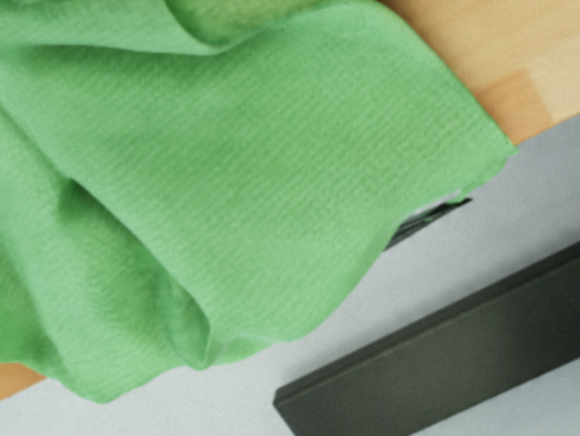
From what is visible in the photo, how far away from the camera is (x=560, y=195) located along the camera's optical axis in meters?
0.94

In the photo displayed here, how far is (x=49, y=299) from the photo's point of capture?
32.2 cm

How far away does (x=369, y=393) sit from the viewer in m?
0.98

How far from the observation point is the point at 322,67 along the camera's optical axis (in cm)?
30.0

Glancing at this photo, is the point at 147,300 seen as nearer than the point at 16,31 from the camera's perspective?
No

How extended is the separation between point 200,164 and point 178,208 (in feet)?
0.03

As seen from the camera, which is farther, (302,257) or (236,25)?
(302,257)

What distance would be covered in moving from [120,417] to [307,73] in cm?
78.5

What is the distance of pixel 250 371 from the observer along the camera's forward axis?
102.2cm

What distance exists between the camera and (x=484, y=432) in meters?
1.02

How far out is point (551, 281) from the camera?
927 millimetres

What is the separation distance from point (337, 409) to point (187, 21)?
737 mm

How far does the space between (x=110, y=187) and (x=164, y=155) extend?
0.01m

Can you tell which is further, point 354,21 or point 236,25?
point 354,21

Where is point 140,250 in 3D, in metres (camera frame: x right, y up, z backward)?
(-0.034, -0.007, -0.312)

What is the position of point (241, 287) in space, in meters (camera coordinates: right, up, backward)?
(-0.011, -0.015, -0.303)

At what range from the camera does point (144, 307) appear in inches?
12.76
